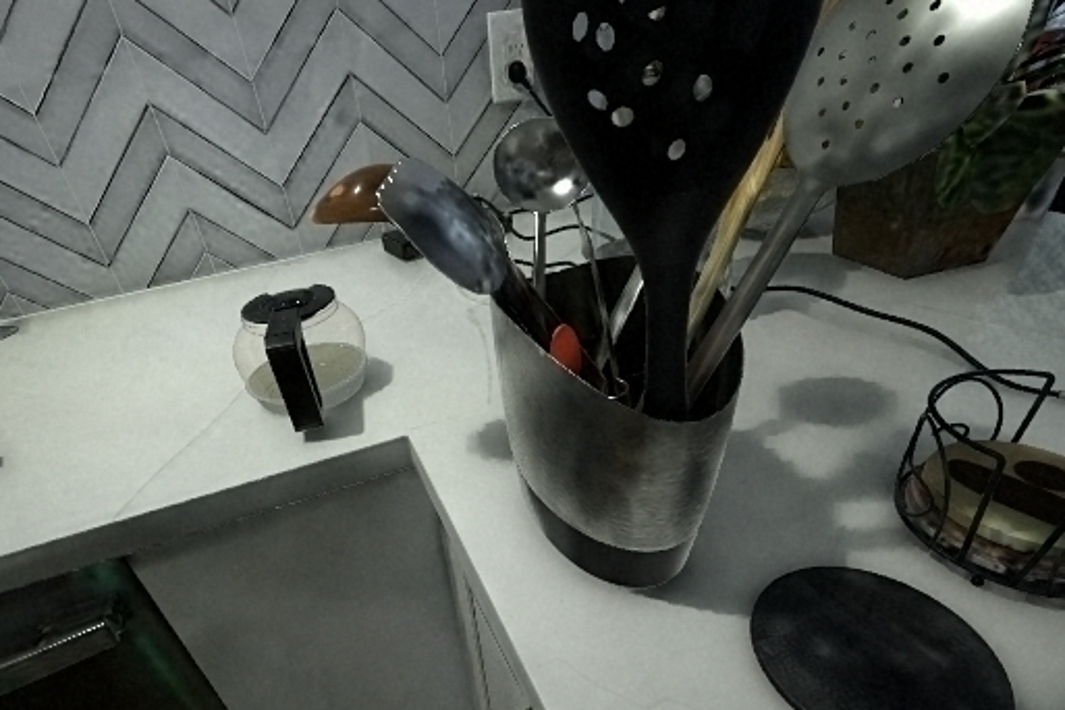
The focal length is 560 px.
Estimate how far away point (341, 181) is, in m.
0.343
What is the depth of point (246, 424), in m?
0.554
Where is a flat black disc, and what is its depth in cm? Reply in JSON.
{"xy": [825, 640], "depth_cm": 29.4}
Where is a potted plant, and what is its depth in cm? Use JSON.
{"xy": [993, 162], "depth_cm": 51.8}
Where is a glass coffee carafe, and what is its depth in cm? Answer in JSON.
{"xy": [287, 364], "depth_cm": 46.5}
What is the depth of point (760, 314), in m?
0.616
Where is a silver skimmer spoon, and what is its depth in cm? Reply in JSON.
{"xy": [974, 40], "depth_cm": 18.7}
